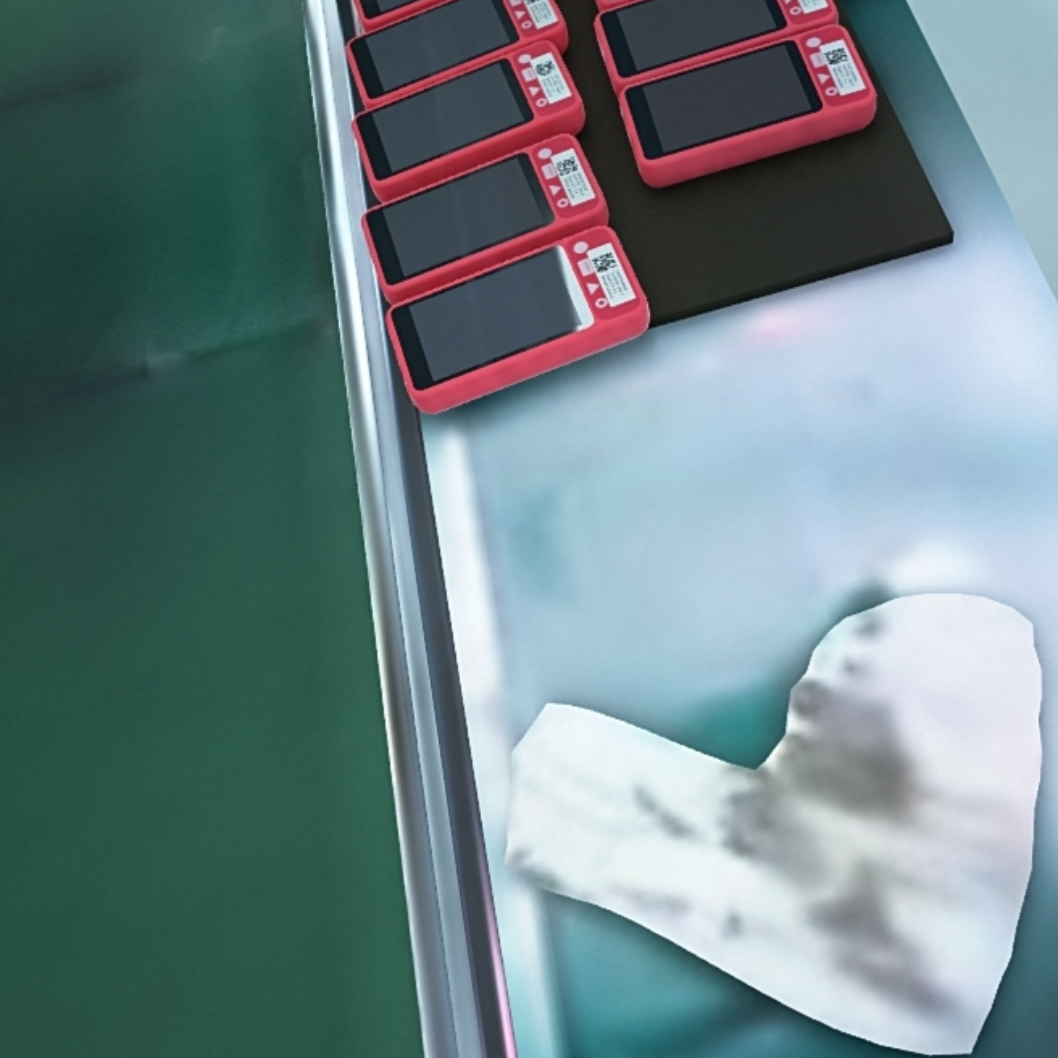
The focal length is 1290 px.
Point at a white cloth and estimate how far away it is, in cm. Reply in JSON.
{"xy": [937, 744], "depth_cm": 48.9}
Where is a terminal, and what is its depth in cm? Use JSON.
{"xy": [471, 344], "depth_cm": 61.5}
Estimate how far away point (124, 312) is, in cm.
72.6
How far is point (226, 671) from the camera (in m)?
0.594
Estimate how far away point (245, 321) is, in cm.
70.0
